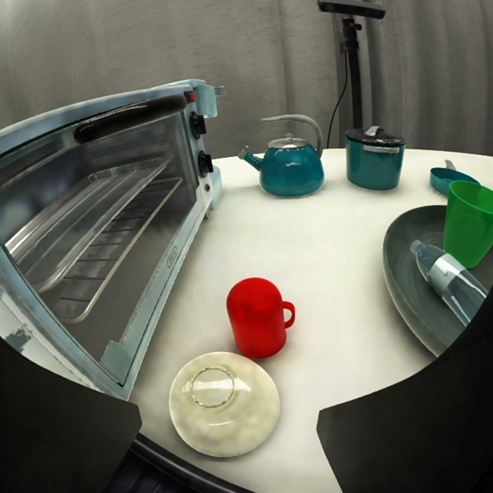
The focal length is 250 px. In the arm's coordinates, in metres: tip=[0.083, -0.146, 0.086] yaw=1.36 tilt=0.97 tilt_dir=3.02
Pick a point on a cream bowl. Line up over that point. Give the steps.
Cream bowl: pixel (207, 387)
Going straight down, the gripper lands at: (249, 447)
Offset right in the picture ~ -0.023 m
Offset up in the picture ~ 0.034 m
Picture right, in the arm's axes = (cos(yaw), sin(yaw)) = (cos(1.36), sin(1.36)) = (0.209, 0.978)
Picture up, in the arm's axes = (-sin(yaw), cos(yaw)) = (-0.978, 0.209)
Move = offset right * picture right + offset up * picture up = -0.023 * (0.209, 0.978) + 0.034 * (-0.978, 0.209) = (-0.038, -0.015) m
Target = tip + move = (0.083, -0.146) + (-0.038, -0.015) = (0.045, -0.161) m
Distance to move = sqrt((-0.038)**2 + (-0.015)**2) = 0.041 m
Lined up before moving (within 0.02 m)? 0.041 >= 0.02, so no
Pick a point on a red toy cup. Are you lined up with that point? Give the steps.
Red toy cup: pixel (245, 306)
Going straight down, the gripper lands at: (249, 447)
Offset right in the picture ~ 0.004 m
Offset up in the picture ~ 0.082 m
Picture right, in the arm's axes = (cos(yaw), sin(yaw)) = (cos(1.36), sin(1.36)) = (0.209, 0.978)
Picture up, in the arm's axes = (-sin(yaw), cos(yaw)) = (-0.978, 0.209)
Move = offset right * picture right + offset up * picture up = 0.004 * (0.209, 0.978) + 0.082 * (-0.978, 0.209) = (-0.079, 0.021) m
Target = tip + move = (0.083, -0.146) + (-0.079, 0.021) = (0.004, -0.125) m
Distance to move = sqrt((-0.079)**2 + 0.021**2) = 0.082 m
Lined up (within 0.02 m)? 0.082 >= 0.02, so no
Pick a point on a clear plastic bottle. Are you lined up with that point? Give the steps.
Clear plastic bottle: pixel (442, 266)
Going straight down, the gripper lands at: (249, 447)
Offset right in the picture ~ 0.181 m
Offset up in the picture ~ 0.109 m
Picture right, in the arm's axes = (cos(yaw), sin(yaw)) = (cos(1.36), sin(1.36)) = (0.209, 0.978)
Picture up, in the arm's axes = (-sin(yaw), cos(yaw)) = (-0.978, 0.209)
Move = offset right * picture right + offset up * picture up = 0.181 * (0.209, 0.978) + 0.109 * (-0.978, 0.209) = (-0.069, 0.200) m
Target = tip + move = (0.083, -0.146) + (-0.069, 0.200) = (0.014, 0.054) m
Distance to move = sqrt((-0.069)**2 + 0.200**2) = 0.212 m
Lined up (within 0.02 m)? 0.212 >= 0.02, so no
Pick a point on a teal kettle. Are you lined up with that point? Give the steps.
Teal kettle: pixel (303, 162)
Going straight down, the gripper lands at: (249, 447)
Offset right in the picture ~ 0.096 m
Offset up in the picture ~ 0.363 m
Picture right, in the arm's axes = (cos(yaw), sin(yaw)) = (cos(1.36), sin(1.36)) = (0.209, 0.978)
Picture up, in the arm's axes = (-sin(yaw), cos(yaw)) = (-0.978, 0.209)
Move = offset right * picture right + offset up * picture up = 0.096 * (0.209, 0.978) + 0.363 * (-0.978, 0.209) = (-0.335, 0.170) m
Target = tip + move = (0.083, -0.146) + (-0.335, 0.170) = (-0.252, 0.024) m
Distance to move = sqrt((-0.335)**2 + 0.170**2) = 0.376 m
Lined up (within 0.02 m)? 0.376 >= 0.02, so no
